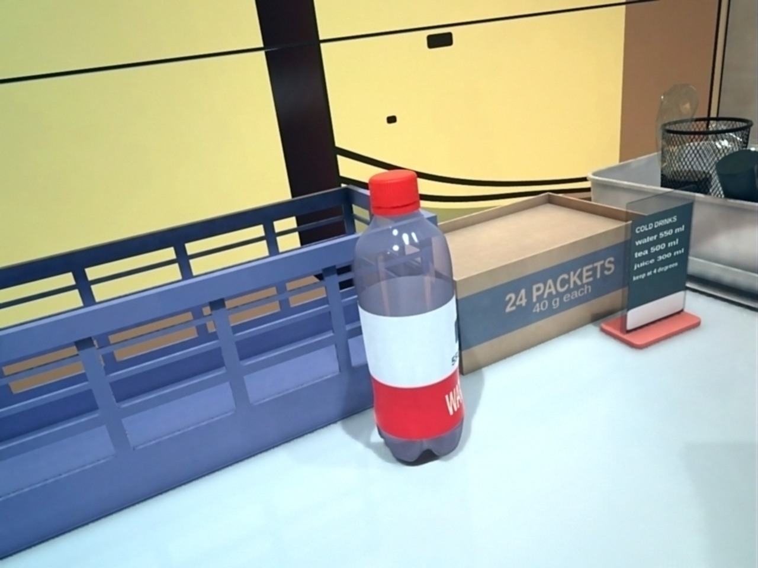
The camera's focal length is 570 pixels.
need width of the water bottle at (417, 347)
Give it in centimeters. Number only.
6.0
